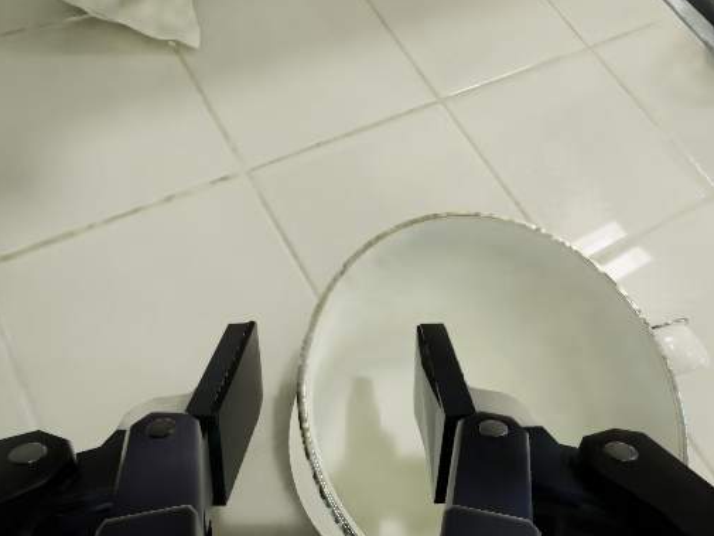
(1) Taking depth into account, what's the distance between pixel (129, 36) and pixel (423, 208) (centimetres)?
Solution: 16.5cm
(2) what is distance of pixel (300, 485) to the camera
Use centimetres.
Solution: 15.9cm
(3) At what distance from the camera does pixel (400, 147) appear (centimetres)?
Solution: 27.3cm
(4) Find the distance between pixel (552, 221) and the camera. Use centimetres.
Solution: 27.2cm
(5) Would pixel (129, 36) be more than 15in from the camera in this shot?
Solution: no
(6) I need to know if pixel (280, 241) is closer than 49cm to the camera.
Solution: yes
